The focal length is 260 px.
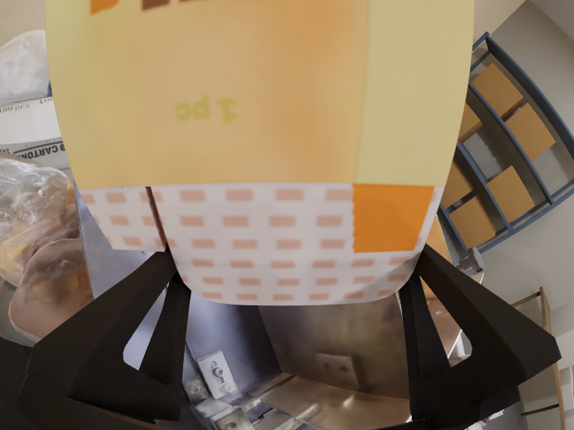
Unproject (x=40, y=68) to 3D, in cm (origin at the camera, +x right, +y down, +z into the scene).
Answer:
(-82.4, -49.1, 49.0)

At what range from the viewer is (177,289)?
9.4 cm

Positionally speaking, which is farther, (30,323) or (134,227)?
(30,323)

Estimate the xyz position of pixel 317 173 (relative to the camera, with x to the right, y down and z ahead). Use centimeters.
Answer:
(0.8, -1.1, 6.9)

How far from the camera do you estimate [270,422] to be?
0.17 meters

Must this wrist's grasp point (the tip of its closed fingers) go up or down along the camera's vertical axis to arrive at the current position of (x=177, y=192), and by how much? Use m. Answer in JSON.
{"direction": "up", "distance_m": 0.017}

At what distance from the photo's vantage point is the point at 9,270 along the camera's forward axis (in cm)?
37.0

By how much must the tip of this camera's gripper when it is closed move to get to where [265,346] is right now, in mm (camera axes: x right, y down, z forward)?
(-27, 134, 154)

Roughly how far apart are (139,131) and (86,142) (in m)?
0.02

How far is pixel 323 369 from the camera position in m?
0.20

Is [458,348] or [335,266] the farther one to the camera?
[458,348]

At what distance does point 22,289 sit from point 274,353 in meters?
0.55

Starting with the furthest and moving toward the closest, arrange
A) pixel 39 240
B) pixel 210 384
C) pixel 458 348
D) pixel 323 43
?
1. pixel 39 240
2. pixel 458 348
3. pixel 210 384
4. pixel 323 43

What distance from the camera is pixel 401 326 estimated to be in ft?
0.47

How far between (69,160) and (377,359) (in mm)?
206

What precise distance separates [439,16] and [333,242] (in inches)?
2.88

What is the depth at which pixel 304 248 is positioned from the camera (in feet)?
0.27

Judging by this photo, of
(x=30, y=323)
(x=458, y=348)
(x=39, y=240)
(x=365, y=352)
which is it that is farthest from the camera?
(x=39, y=240)

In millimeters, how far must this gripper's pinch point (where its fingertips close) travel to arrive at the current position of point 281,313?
155

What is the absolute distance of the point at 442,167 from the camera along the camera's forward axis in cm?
6.7

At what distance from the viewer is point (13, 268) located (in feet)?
1.24

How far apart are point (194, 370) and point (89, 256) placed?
5.68 inches

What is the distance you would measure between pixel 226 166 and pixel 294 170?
0.02m

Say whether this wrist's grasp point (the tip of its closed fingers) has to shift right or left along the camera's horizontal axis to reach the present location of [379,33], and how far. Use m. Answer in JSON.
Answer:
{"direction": "right", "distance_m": 0.018}

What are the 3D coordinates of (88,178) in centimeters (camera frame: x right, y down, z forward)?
(-6.5, -1.2, 6.7)

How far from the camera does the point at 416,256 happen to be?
8.7 centimetres

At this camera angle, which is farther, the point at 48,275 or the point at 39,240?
the point at 39,240
